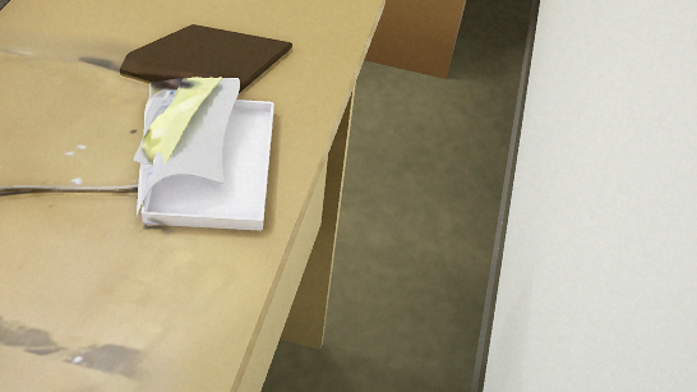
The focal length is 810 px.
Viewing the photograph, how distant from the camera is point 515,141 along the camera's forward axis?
185.1 cm

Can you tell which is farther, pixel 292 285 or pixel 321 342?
pixel 321 342

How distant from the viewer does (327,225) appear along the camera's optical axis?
127.2 centimetres

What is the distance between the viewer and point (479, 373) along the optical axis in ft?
4.717

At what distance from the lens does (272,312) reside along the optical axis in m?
1.008

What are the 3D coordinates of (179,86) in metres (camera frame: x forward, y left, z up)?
(0.782, 0.163, 0.106)

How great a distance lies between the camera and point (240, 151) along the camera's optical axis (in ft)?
2.545

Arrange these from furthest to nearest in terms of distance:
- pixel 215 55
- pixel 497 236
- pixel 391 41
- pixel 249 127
pixel 391 41 → pixel 497 236 → pixel 215 55 → pixel 249 127

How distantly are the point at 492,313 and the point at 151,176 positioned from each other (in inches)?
37.47

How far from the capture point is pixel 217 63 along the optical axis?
853 millimetres

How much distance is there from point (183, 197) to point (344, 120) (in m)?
0.415

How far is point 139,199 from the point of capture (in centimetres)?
70.8

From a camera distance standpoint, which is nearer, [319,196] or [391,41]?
[319,196]

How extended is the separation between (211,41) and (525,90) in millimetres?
1244

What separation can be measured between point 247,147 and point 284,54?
5.94 inches

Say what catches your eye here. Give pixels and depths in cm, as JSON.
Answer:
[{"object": "light grey sheet", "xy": [211, 119], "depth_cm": 76.4}, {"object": "pale yellow paper", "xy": [174, 128], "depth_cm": 73.5}]

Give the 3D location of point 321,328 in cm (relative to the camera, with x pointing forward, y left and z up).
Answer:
(148.5, 5.0, -24.2)

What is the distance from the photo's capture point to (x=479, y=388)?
140.9 cm
